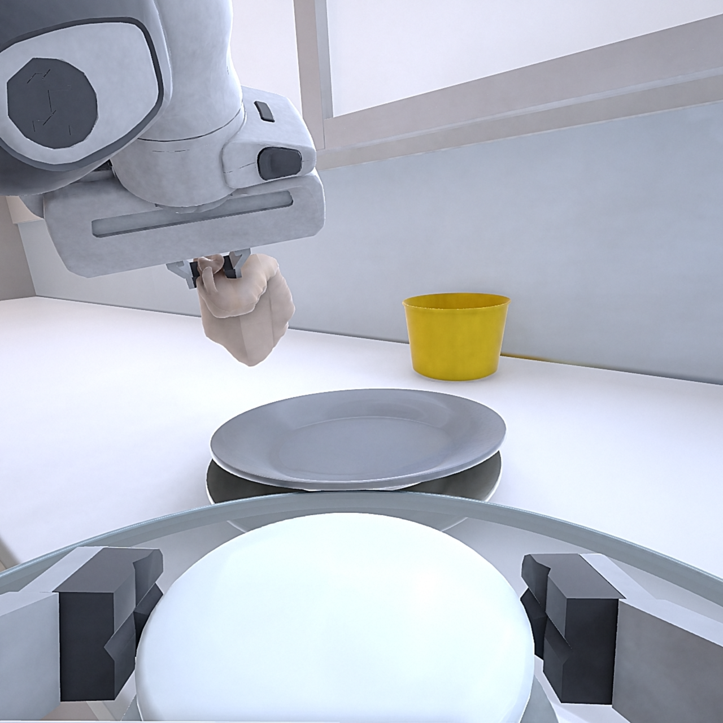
I need to know: is the yellow tub at pixel 441,352 over 130 centimetres from the camera? Write 1 for yes and 0 for no.
Answer:
0
Checking: how far is the point at 78,145 from the yellow tub at pixel 441,352?
Answer:
42.8 centimetres
Which lies at the greater depth: the point at 235,593 or the point at 293,186?
Answer:
The point at 293,186
distance from the plate at pixel 394,451 to the point at 238,223?
Answer:
21.4 centimetres
i need the depth for the point at 107,217
Answer:
29.1 centimetres
Tell me the distance between the point at 107,217 and the point at 293,186.
Answer:
12.8 centimetres
